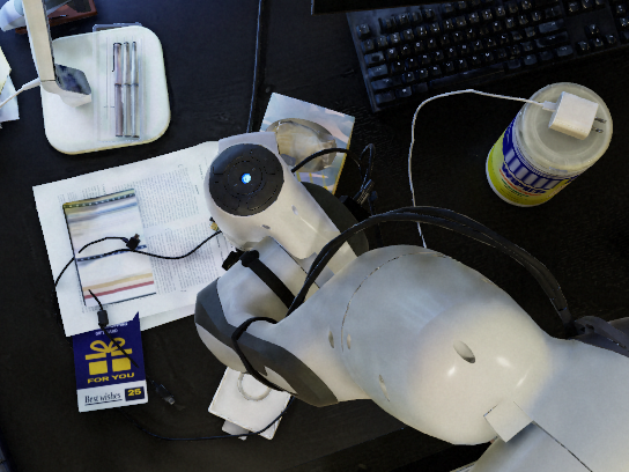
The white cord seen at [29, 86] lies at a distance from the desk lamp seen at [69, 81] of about 5.4cm.
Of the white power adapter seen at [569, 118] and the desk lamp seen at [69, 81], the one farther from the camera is the desk lamp.
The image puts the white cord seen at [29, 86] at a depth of 114.7cm.
